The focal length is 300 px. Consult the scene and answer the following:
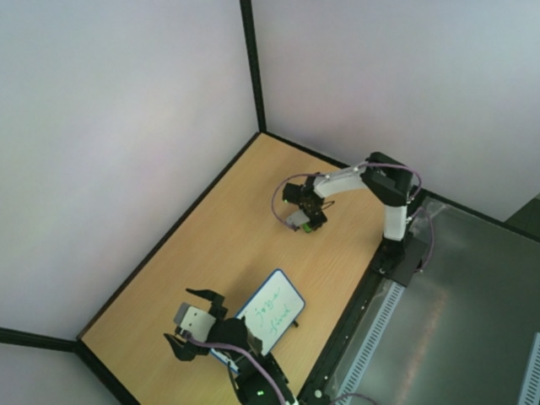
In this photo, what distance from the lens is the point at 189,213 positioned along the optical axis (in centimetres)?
127.6

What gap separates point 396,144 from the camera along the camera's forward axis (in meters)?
1.124

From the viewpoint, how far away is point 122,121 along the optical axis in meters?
0.825

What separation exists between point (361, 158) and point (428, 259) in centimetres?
47.2

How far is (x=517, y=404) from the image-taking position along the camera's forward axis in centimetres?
84.0

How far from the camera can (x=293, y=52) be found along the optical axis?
1.072m

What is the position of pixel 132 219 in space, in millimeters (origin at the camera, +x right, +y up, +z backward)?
(-483, -61, -1031)

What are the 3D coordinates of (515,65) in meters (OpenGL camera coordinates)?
(0.581, 0.325, -0.745)

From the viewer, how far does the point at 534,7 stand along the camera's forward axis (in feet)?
2.137

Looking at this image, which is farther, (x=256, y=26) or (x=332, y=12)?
(x=256, y=26)

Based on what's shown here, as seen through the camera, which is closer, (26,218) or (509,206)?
(26,218)

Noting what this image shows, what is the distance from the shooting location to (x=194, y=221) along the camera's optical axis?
1.228 m

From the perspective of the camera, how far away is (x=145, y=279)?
1.116 metres

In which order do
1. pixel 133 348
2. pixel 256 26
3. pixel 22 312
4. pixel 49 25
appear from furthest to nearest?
pixel 256 26, pixel 133 348, pixel 22 312, pixel 49 25

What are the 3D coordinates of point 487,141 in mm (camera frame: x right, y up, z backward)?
(641, 181, -925)

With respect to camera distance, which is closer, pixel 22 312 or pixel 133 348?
pixel 22 312

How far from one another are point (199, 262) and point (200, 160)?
40.8 centimetres

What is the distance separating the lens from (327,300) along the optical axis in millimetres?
1023

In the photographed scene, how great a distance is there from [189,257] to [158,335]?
0.287 meters

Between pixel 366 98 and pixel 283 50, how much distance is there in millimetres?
345

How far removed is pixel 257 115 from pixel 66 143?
87.2cm

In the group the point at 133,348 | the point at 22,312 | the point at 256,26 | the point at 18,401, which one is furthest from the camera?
the point at 256,26

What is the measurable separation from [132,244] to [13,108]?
1.982ft
